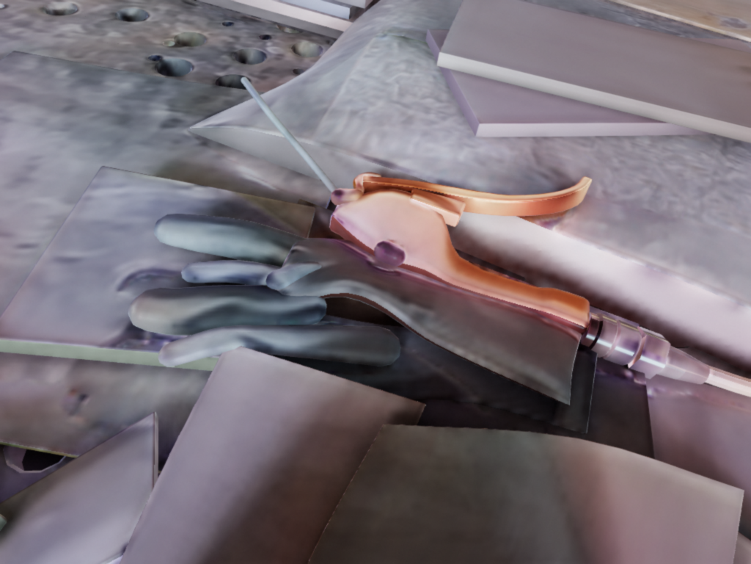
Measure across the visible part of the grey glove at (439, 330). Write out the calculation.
Physical size: about 19.4 cm
Endpoints: (173, 287), (596, 356)
Size in the image = sqrt((596 - 173)^2 + (356 - 287)^2) = 429 px
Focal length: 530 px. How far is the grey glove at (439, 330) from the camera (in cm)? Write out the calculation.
Depth = focal length * physical size / size in the image = 530 * 19.4 / 429 = 24.0 cm
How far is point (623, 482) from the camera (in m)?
0.194
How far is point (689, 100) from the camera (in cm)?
33.8
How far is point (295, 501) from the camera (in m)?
0.187
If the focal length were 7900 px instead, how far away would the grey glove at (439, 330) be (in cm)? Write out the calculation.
Depth = focal length * physical size / size in the image = 7900 * 19.4 / 429 = 357.2 cm
